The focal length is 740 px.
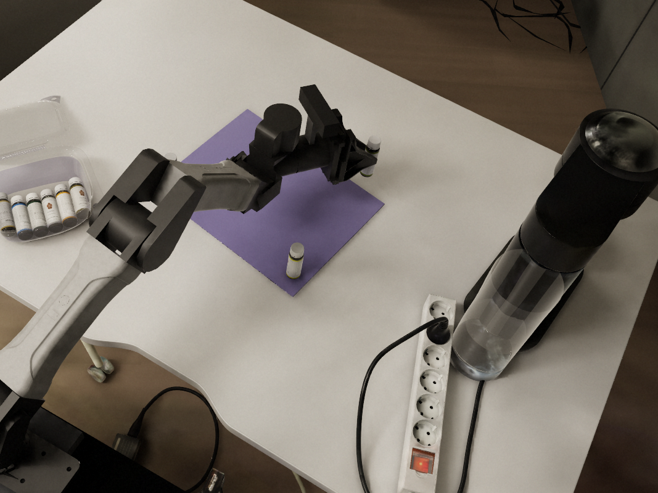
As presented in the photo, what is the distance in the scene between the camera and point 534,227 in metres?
0.99

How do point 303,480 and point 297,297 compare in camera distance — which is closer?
point 297,297

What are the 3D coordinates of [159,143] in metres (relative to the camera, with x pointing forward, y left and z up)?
(1.346, 0.309, 0.187)

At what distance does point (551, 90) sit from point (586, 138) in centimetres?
171.1

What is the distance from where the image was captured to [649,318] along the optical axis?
2.18 metres

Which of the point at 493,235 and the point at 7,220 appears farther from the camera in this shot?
the point at 493,235

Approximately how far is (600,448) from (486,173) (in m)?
0.94

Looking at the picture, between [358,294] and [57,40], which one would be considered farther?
[57,40]

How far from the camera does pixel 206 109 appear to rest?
140.7cm

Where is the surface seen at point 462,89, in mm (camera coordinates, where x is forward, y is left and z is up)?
(2614, -471, 554)

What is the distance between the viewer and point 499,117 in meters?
2.56

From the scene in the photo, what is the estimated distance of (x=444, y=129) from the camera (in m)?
1.46

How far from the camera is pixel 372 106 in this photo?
1.47m

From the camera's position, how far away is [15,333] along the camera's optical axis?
74.63 inches

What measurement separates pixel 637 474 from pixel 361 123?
1191 millimetres

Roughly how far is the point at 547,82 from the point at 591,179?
1785 mm

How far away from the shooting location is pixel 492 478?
1.08 metres
